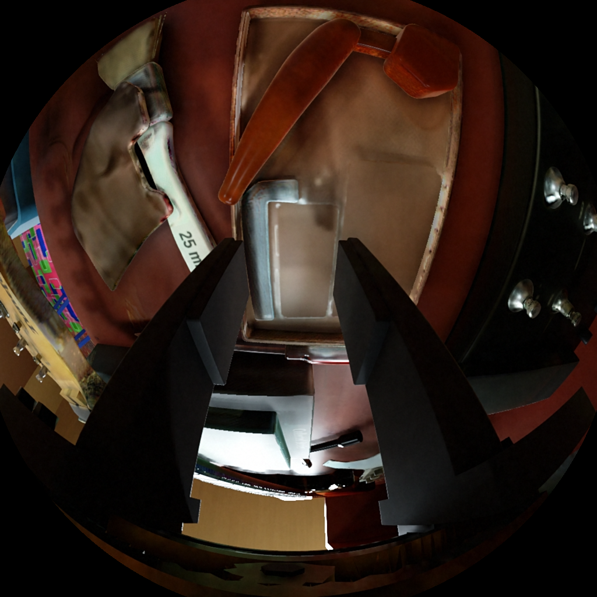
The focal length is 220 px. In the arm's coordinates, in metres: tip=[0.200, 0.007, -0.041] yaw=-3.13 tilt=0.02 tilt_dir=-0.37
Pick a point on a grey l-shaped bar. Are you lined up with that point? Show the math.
Grey l-shaped bar: at (256, 270)
Where the gripper would land: (292, 245)
Gap right in the image: about -0.017 m
Gap up in the image: about -0.011 m
Image right, in the arm's axes = (cos(yaw), sin(yaw)) = (cos(-3.13), sin(-3.13)) = (-1.000, -0.012)
Image up, in the arm's axes = (-sin(yaw), cos(yaw)) = (0.012, -1.000)
Move = gap right * image right + gap up * image up = -0.017 * (-1.000, -0.012) + (-0.011) * (0.012, -1.000) = (0.017, 0.011) m
Target = tip + move = (0.200, 0.007) + (0.017, 0.011) = (0.217, 0.018) m
Length of the move = sqrt(0.017^2 + 0.011^2) = 0.02025 m
Lined up (within 0.02 m)? 0.02025 >= 0.02, so no
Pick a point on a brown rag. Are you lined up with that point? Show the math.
Brown rag: at (102, 210)
Where the gripper would land: (292, 245)
Gap right in the image: about -0.097 m
Gap up in the image: about 0.029 m
Image right, in the arm's axes = (cos(yaw), sin(yaw)) = (cos(-3.13), sin(-3.13)) = (-1.000, -0.012)
Image up, in the arm's axes = (-sin(yaw), cos(yaw)) = (0.012, -1.000)
Move = gap right * image right + gap up * image up = -0.097 * (-1.000, -0.012) + 0.029 * (0.012, -1.000) = (0.097, -0.028) m
Target = tip + move = (0.200, 0.007) + (0.097, -0.028) = (0.297, -0.021) m
Length of the move = sqrt(0.097^2 + (-0.028)^2) = 0.101 m
Lined up (within 0.02 m)? 0.101 >= 0.02, so no
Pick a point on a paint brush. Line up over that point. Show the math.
Paint brush: at (186, 223)
Where the gripper would land: (292, 245)
Gap right in the image: about -0.046 m
Gap up in the image: about 0.015 m
Image right, in the arm's axes = (cos(yaw), sin(yaw)) = (cos(-3.13), sin(-3.13)) = (-1.000, -0.012)
Image up, in the arm's axes = (-sin(yaw), cos(yaw)) = (0.012, -1.000)
Move = gap right * image right + gap up * image up = -0.046 * (-1.000, -0.012) + 0.015 * (0.012, -1.000) = (0.046, -0.014) m
Target = tip + move = (0.200, 0.007) + (0.046, -0.014) = (0.246, -0.007) m
Length of the move = sqrt(0.046^2 + (-0.014)^2) = 0.048 m
Lined up already (within 0.02 m)? 0.048 >= 0.02, so no
